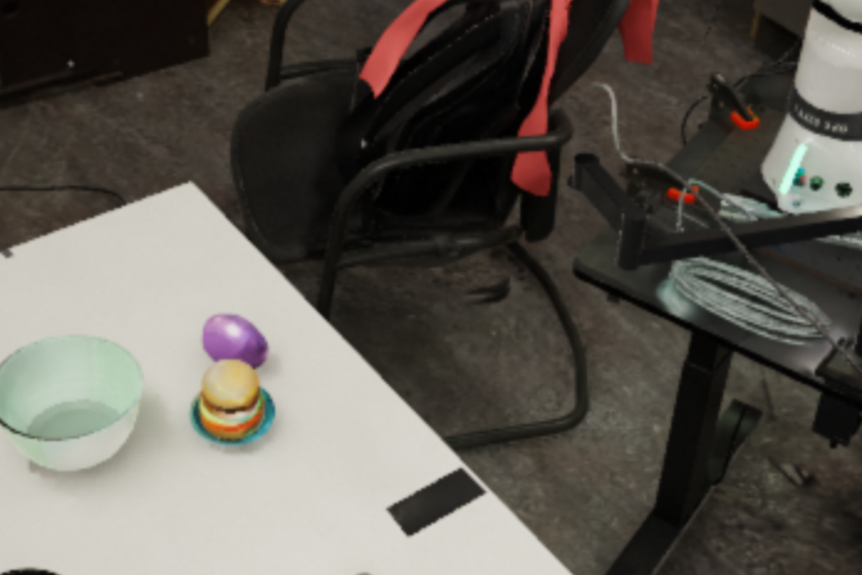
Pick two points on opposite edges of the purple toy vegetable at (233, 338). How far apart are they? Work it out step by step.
True span: about 7.4 cm
Endpoints: (203, 333), (267, 345)
Span in the image = sqrt((267 - 203)^2 + (345 - 333)^2) = 65 px
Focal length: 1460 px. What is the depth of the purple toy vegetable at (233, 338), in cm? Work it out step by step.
Distance = focal length * true span / span in the image = 1460 * 7.4 / 65 = 166.2 cm
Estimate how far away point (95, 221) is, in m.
1.895
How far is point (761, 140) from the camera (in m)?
2.080
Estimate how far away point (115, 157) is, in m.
3.282
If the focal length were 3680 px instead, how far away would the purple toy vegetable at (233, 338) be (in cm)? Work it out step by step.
Distance = focal length * true span / span in the image = 3680 * 7.4 / 65 = 419.0 cm
